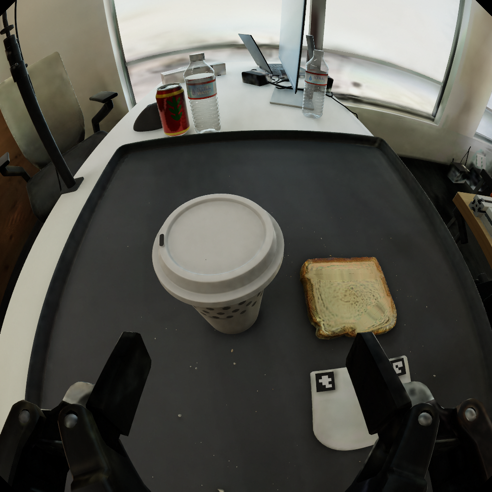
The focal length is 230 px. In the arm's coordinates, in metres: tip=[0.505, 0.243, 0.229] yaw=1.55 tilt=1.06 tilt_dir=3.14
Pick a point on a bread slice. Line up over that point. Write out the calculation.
Bread slice: at (346, 303)
Where the gripper would land: (250, 365)
Error right in the image ≈ 0.106 m
Error up in the image ≈ 0.059 m
Image right, in the arm's axes = (cos(yaw), sin(yaw)) = (cos(1.55), sin(1.55)) = (0.021, 1.000)
Image up, in the arm's axes = (-sin(yaw), cos(yaw)) = (-1.000, 0.021)
Move = error right * image right + error up * image up = 0.106 * (0.021, 1.000) + 0.059 * (-1.000, 0.021) = (-0.057, 0.107) m
Goal = tip + move = (0.505, 0.243) + (-0.057, 0.107) = (0.448, 0.350) m
Distance to move = sqrt((-0.057)^2 + 0.107^2) = 0.121 m
Lined up before moving (within 0.02 m)? 0.121 >= 0.02, so no
